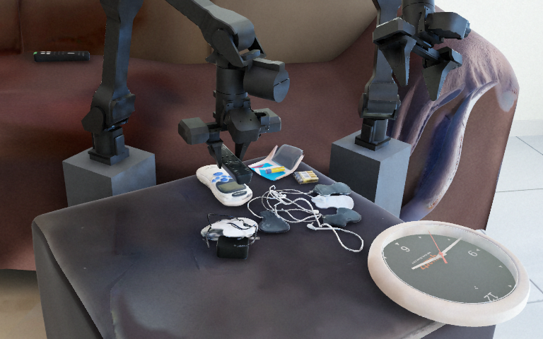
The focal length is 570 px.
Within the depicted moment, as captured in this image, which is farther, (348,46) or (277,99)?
(348,46)

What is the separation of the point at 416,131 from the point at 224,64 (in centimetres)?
75.8

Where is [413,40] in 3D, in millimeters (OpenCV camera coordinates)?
(232, -211, 937)

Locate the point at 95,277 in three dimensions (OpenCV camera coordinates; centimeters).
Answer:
(-27.5, 16.9, 89.2)

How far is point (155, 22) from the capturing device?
1808 millimetres

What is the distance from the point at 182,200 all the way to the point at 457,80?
2.822 feet

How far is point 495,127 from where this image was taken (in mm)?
1630

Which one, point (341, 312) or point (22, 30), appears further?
point (22, 30)

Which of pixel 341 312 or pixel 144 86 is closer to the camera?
pixel 341 312

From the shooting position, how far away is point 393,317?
0.841 m

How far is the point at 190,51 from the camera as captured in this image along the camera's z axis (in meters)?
1.874

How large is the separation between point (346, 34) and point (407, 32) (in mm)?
1048

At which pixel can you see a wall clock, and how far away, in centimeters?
(453,265), 89.3 centimeters

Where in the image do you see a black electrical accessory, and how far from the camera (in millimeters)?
(229,247), 940 millimeters

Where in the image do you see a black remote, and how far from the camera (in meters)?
(230, 157), 1.096 meters

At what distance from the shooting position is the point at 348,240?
3.333 feet

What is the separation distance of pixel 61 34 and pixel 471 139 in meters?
1.264

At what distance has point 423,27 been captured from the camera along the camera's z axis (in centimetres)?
96.4

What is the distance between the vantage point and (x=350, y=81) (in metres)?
1.826

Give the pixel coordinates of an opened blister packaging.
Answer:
(293,155)

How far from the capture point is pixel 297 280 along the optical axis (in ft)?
2.982
